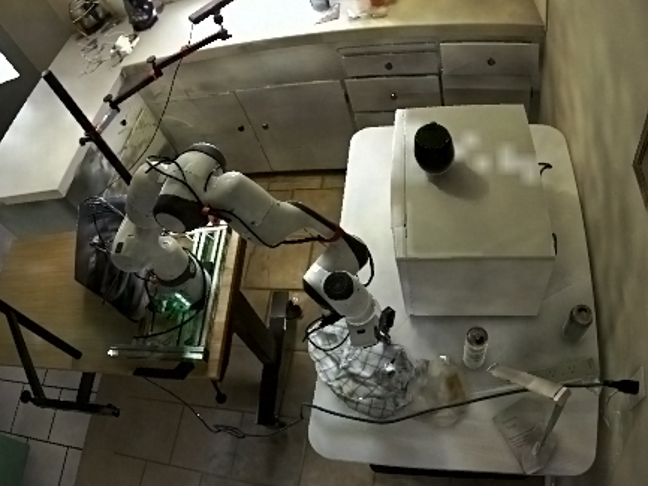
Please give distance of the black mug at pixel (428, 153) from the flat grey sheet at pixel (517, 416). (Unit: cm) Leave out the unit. 70
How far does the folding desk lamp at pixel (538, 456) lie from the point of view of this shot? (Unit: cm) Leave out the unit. 109
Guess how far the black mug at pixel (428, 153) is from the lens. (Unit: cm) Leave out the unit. 121
